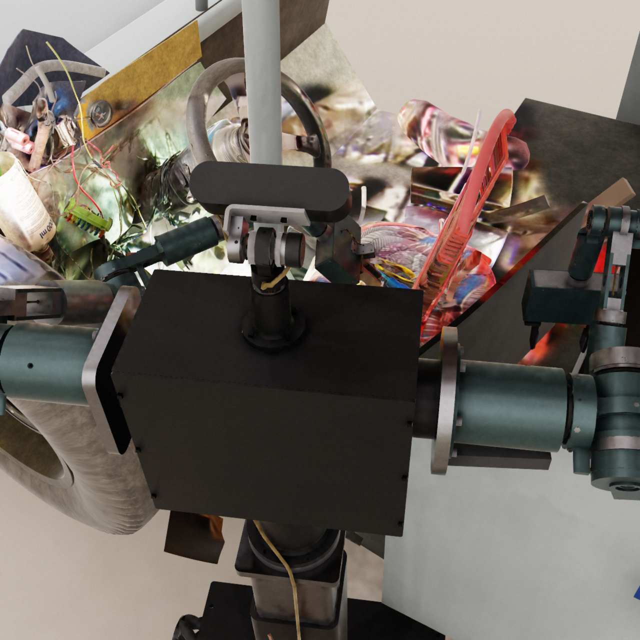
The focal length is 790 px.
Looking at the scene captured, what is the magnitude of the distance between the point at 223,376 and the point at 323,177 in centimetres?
22.4

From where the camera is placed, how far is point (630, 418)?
2.710 feet

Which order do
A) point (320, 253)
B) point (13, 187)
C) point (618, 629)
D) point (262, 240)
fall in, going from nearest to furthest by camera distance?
point (262, 240)
point (618, 629)
point (13, 187)
point (320, 253)

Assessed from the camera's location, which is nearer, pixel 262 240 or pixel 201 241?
pixel 262 240

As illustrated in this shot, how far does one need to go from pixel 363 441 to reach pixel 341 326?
4.90 inches

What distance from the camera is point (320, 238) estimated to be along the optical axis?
4.895ft

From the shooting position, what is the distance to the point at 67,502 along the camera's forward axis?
1619mm

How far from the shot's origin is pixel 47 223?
1440mm

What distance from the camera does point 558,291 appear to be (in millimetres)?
1288

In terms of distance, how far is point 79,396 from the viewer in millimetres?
906

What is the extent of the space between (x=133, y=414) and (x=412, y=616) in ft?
3.18

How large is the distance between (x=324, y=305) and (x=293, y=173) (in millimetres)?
173

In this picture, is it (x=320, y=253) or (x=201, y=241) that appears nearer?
(x=201, y=241)

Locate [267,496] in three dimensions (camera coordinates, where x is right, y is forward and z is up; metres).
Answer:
(-0.063, 0.938, -0.210)

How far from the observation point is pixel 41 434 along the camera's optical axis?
66.53 inches

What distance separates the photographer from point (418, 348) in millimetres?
820

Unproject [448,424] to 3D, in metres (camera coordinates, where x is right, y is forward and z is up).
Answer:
(0.132, 0.809, -0.107)
